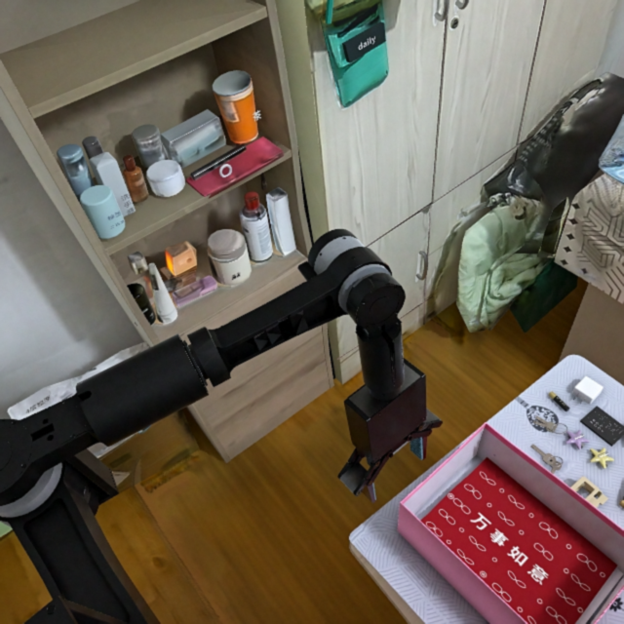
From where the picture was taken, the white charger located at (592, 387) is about 108.8 centimetres away.
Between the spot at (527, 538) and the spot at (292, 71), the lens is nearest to the spot at (527, 538).
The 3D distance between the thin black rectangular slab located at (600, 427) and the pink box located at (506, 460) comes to 21.2 centimetres.
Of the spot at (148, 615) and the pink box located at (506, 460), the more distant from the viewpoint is the pink box located at (506, 460).
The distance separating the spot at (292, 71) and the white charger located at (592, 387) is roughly 83.5 centimetres.
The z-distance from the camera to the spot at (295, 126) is 130.1 centimetres.
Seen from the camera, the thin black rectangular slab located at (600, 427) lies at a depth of 105.1 centimetres.
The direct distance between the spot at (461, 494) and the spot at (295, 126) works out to 82.4 centimetres.
